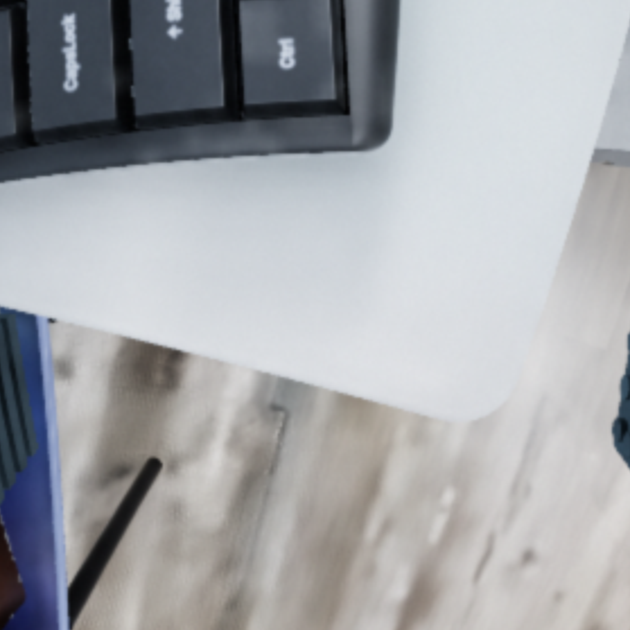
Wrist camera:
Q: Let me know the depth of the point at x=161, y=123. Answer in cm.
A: About 12.8 centimeters.
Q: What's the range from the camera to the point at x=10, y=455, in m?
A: About 0.083 meters.
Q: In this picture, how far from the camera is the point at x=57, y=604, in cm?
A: About 62.0 centimeters.
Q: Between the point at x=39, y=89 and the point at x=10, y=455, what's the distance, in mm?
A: About 73 millimeters.
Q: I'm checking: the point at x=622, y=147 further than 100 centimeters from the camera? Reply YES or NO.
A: NO.
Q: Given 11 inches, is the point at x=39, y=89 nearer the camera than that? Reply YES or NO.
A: YES.
